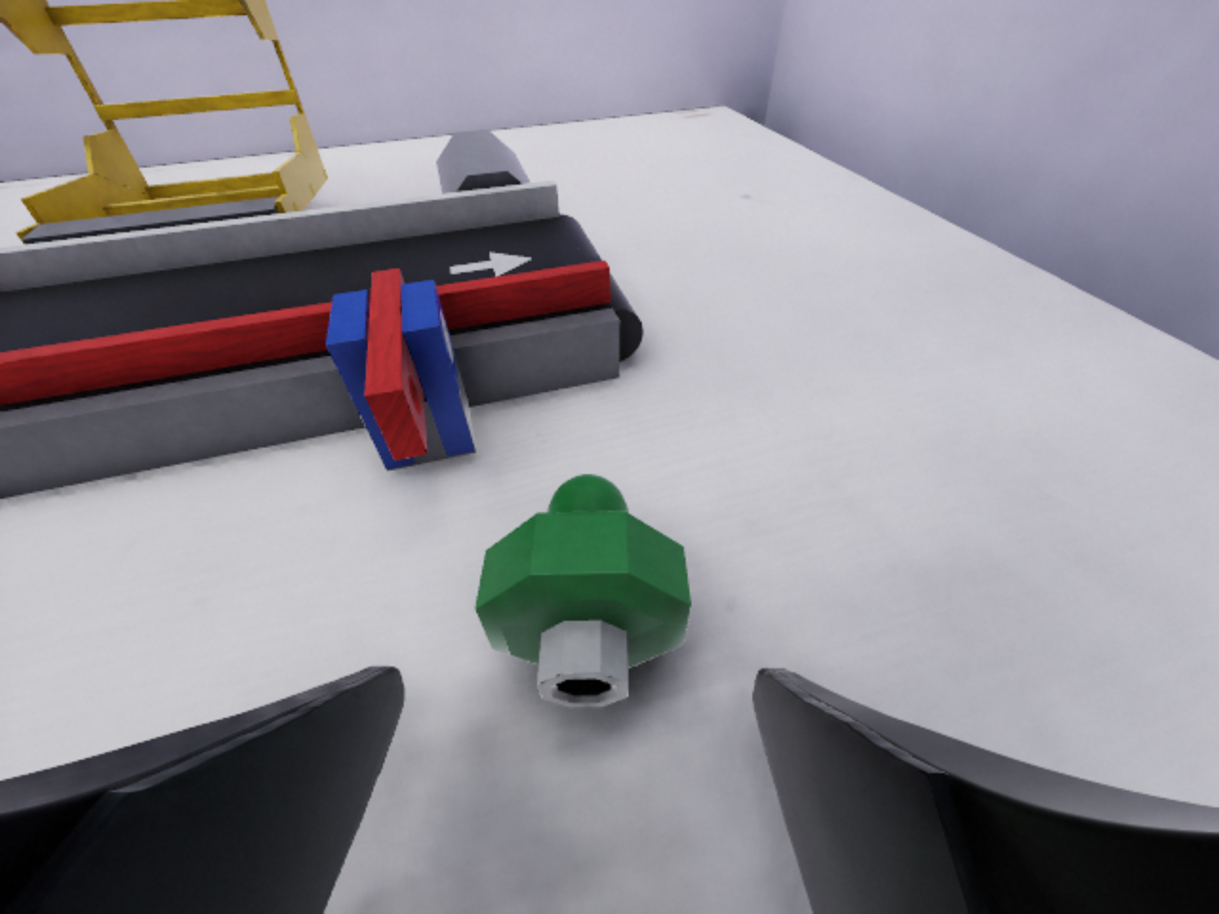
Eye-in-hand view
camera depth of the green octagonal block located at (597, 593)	4.4 inches
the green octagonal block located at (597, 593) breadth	1.9 inches
